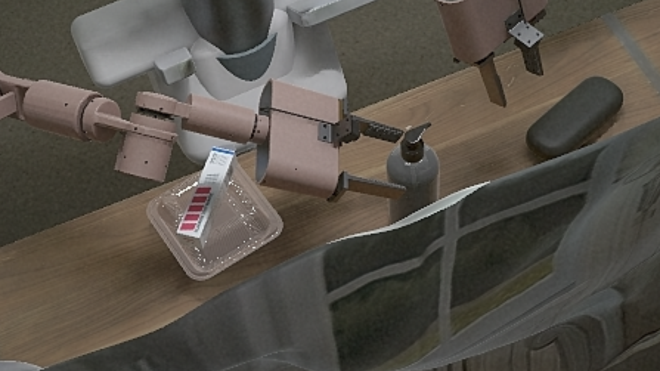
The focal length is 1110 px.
<question>Please estimate how far the clear clamshell container at (236, 225) lies from the dark glasses case at (586, 120). I need it in meters. No need to be exact. Just the number.</question>
<answer>0.5</answer>
<question>Find which of the dark glasses case at (586, 120) and the spot at pixel (358, 45) lies farther from the camera.</question>
<answer>spot at pixel (358, 45)</answer>
<question>Farther one, the clear clamshell container at (236, 225) or the spot at pixel (552, 0)?</question>
<answer>spot at pixel (552, 0)</answer>
<question>From this vantage point, how far off is the spot at pixel (203, 136) (meters)? No need to be exact. Just the number.</question>
<answer>1.9</answer>
